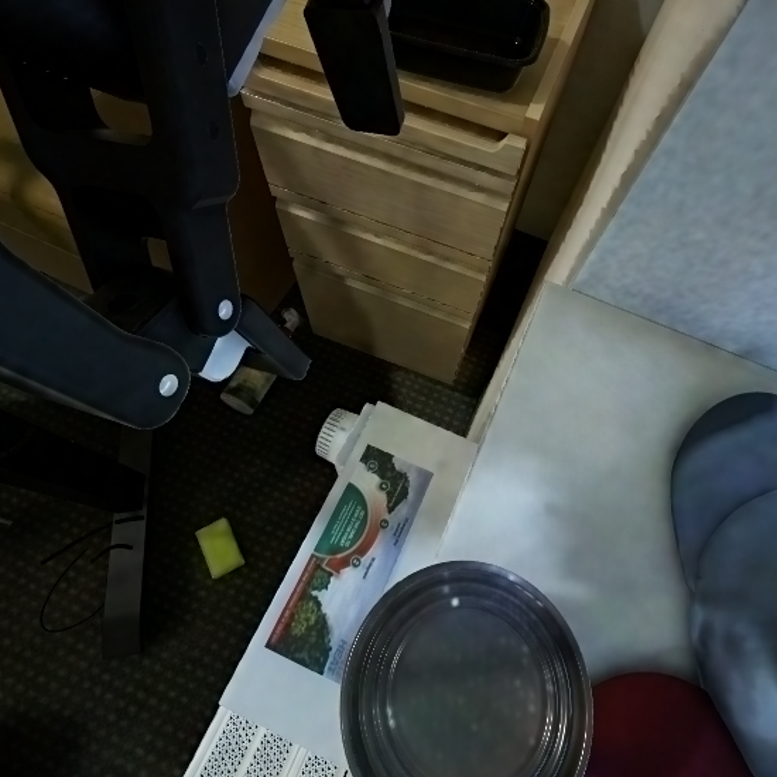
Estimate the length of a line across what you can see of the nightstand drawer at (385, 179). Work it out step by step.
Actual size ≈ 38.4 cm
Endpoints: (254, 137), (504, 217)
Apparent size = √((504 - 254)² + (217 - 137)²) = 262 px
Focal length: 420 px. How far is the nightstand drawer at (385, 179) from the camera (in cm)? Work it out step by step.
Depth = focal length · actual size / apparent size = 420 · 38.4 / 262 = 61.6 cm
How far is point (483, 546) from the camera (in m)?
0.251
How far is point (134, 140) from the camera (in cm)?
6.7
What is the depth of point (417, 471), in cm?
44.1
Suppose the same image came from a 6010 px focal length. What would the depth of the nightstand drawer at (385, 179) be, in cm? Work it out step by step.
Depth = focal length · actual size / apparent size = 6010 · 38.4 / 262 = 880.9 cm
